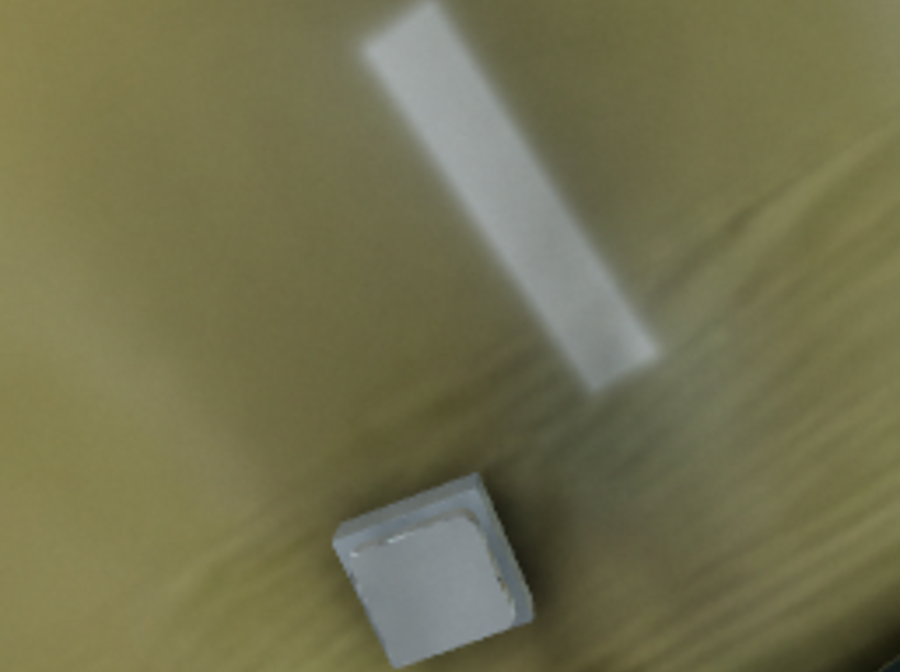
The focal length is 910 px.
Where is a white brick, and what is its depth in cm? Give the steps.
Location: (404, 561)
Endpoints: (360, 600), (507, 545)
Size in pixels = sqrt((507 - 360)^2 + (600 - 545)^2) = 157 px
Physical size ≈ 3.1 cm
Distance from the camera = focal length * physical size / size in pixels = 910 * 3.1 / 157 = 18.0 cm
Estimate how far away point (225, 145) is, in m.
0.167
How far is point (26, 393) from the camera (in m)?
0.181
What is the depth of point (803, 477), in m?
0.188
